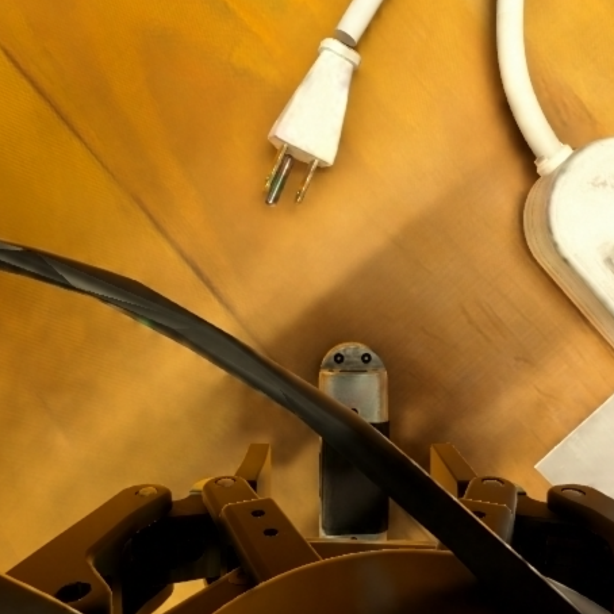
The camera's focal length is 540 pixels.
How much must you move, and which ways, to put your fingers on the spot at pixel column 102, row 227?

That's 94mm to the left, 87mm up and 18mm forward.

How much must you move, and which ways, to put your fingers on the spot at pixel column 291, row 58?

That's 22mm to the left, 151mm up and 18mm forward.

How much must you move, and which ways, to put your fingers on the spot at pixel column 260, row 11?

That's 33mm to the left, 168mm up and 18mm forward.

